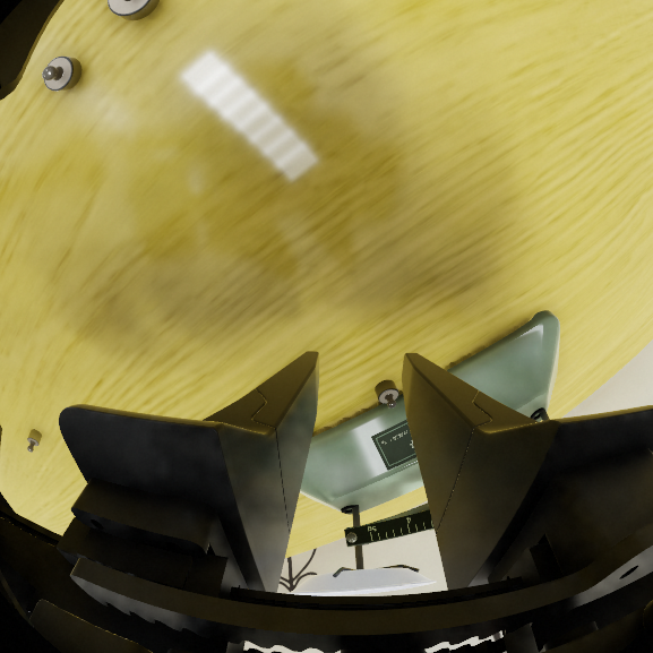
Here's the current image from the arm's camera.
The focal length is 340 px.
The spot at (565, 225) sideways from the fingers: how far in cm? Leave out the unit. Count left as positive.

-10.5

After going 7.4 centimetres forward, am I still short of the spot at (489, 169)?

no

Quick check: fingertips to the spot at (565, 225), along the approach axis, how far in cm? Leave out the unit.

5.1

